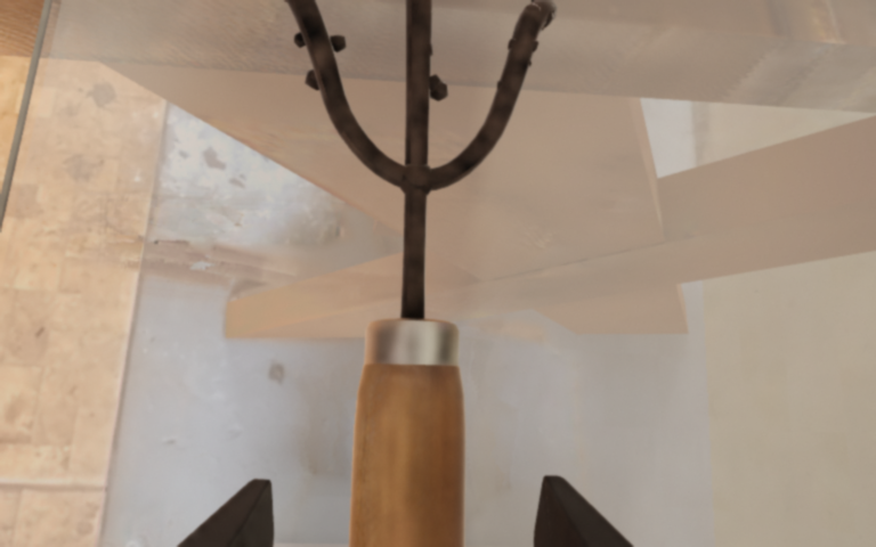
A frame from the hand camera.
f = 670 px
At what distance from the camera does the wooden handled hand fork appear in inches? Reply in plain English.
That's 4.5 inches.
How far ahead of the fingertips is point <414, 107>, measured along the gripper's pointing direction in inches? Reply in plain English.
Approx. 1.9 inches.
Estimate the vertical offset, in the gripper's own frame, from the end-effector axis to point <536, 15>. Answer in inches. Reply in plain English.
Move the gripper 2.8 inches up.
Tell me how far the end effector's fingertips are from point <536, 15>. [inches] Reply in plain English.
4.0 inches away.
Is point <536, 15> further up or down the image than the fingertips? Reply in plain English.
In the image, point <536, 15> appears further up.
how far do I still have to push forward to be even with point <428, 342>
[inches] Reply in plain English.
Looks like 0.7 inches.
